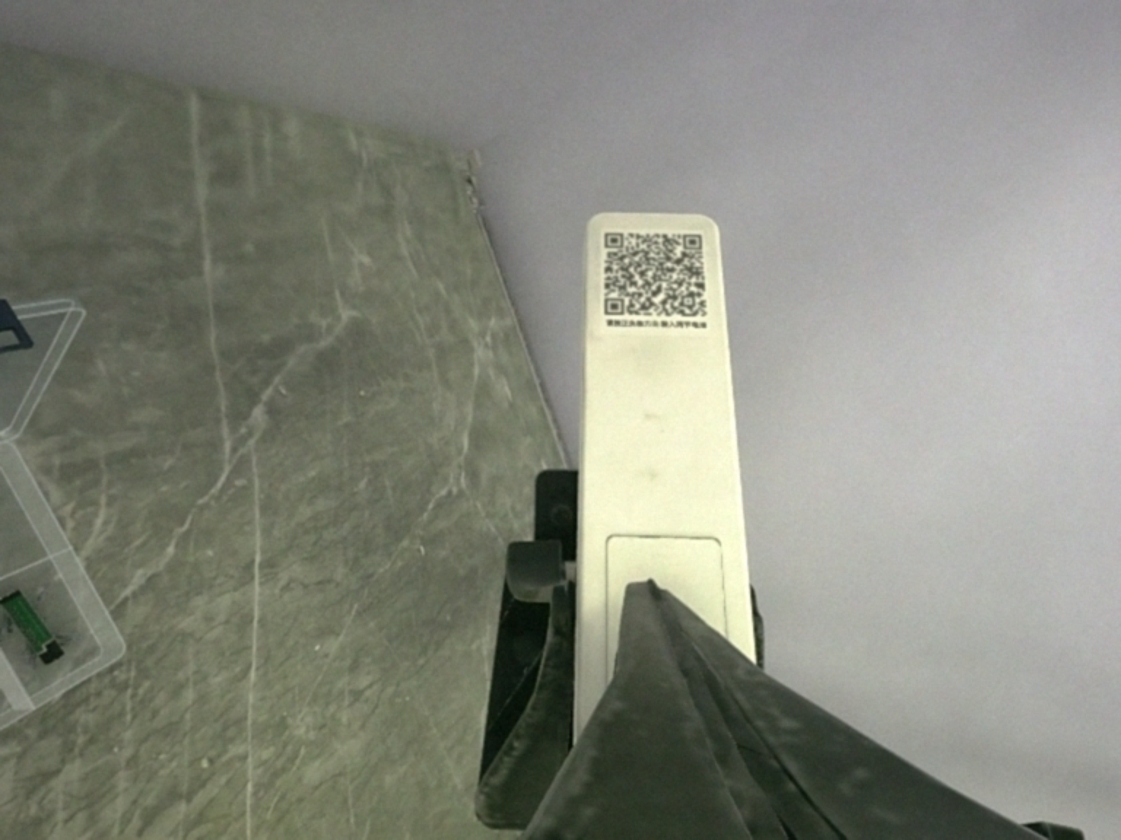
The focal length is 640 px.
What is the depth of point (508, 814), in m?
0.173
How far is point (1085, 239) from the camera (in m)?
0.552
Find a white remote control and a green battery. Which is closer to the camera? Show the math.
White remote control: pixel (663, 476), depth ≈ 14.1 cm
Green battery: pixel (24, 607), depth ≈ 34.1 cm
Compare the depths: 14.1 < 34.1
Answer: white remote control
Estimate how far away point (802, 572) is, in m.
0.749
